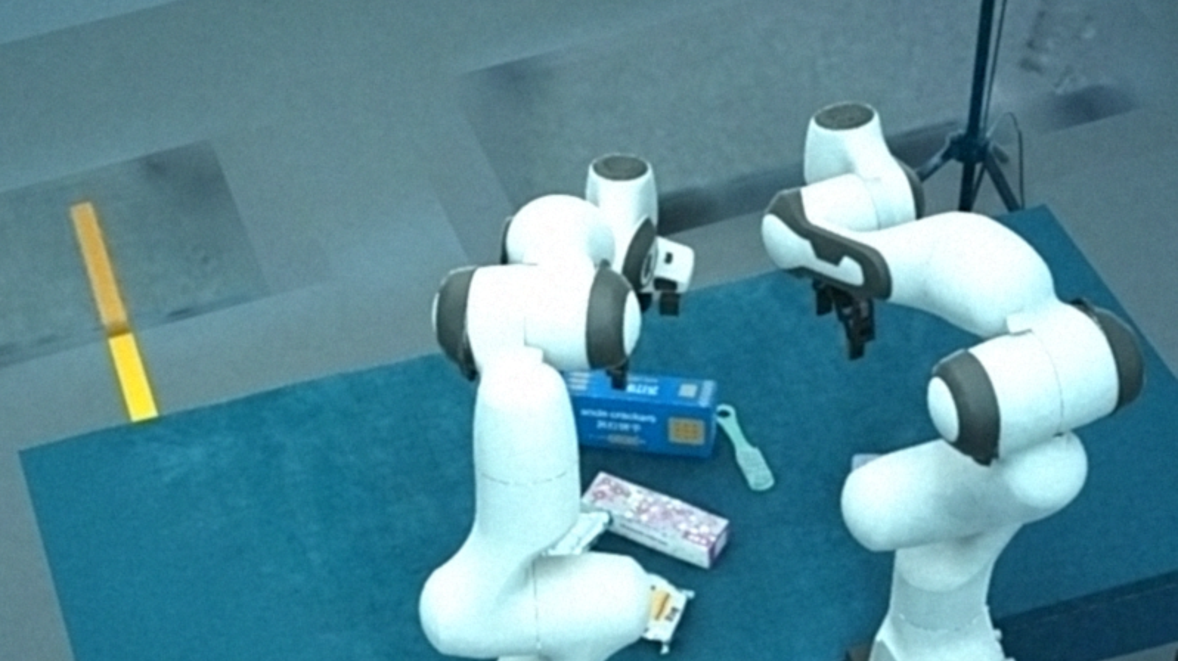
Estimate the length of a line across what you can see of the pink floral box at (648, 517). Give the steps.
Real size ≈ 19.5 cm
Opposite edges: (586, 492), (723, 547)
Size in pixels = √((723 − 586)² + (547 − 492)²) = 148 px
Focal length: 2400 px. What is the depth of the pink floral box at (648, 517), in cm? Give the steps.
Depth = focal length × real size ÷ size in pixels = 2400 × 19.5 ÷ 148 = 316.2 cm
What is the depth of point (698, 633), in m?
3.055
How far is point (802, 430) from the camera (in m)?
3.271
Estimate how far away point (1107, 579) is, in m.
3.059
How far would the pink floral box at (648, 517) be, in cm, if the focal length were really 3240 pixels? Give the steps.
Depth = focal length × real size ÷ size in pixels = 3240 × 19.5 ÷ 148 = 426.9 cm
